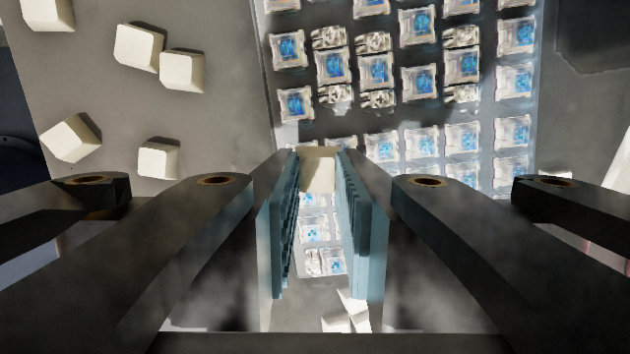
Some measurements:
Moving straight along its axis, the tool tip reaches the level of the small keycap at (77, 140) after 3.0 cm.
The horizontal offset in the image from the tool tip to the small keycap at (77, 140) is 11.4 cm left.
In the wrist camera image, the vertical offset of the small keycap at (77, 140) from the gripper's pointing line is 1.1 cm up.
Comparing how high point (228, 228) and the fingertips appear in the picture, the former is lower.
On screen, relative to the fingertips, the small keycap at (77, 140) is higher.
